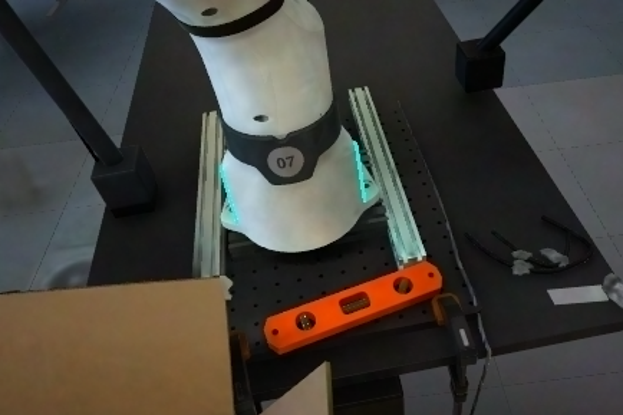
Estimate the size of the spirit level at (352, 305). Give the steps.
True span ~ 19.3 cm
Endpoints: (267, 338), (440, 273)
Span in the image = sqrt((440 - 267)**2 + (338 - 273)**2) = 185 px
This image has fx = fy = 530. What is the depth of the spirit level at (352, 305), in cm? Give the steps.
Distance from the camera = focal length * true span / span in the image = 530 * 19.3 / 185 = 55.3 cm
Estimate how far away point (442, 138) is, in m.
0.789
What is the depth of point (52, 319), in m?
0.366
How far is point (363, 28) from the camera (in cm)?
105.9
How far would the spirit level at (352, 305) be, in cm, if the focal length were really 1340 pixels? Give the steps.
Distance from the camera = focal length * true span / span in the image = 1340 * 19.3 / 185 = 139.8 cm
